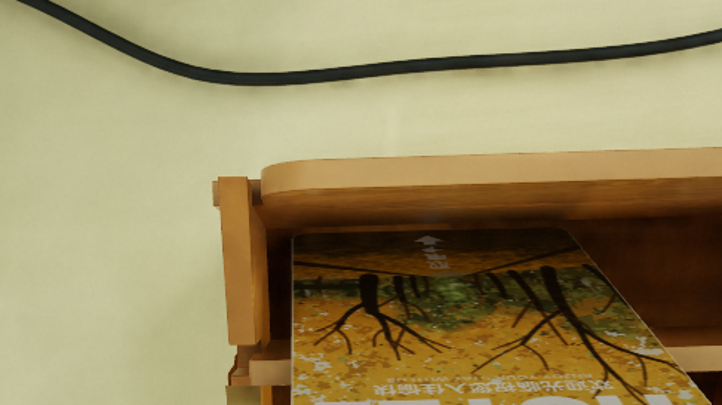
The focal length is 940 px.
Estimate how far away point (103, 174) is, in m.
0.257
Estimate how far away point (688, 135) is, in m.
0.257
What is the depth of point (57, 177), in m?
0.257
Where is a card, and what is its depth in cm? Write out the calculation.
Position in the image: (507, 319)
Edge pixels: (292, 358), (665, 349)
Size in the image = √((665 - 292)² + (358 - 349)²) = 373 px
Real size ≈ 5.4 cm
Distance = focal length × real size / size in the image = 940 × 5.4 / 373 = 13.6 cm
